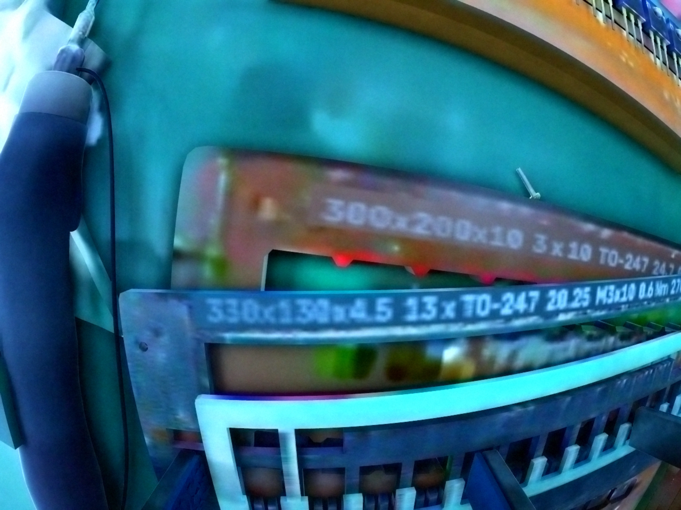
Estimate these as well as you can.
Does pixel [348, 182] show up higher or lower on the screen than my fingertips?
Higher.

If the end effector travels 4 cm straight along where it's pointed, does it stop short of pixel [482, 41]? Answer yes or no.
No.

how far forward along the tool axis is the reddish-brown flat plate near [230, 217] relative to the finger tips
Around 1.1 cm.

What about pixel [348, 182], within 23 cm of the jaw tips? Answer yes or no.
Yes.

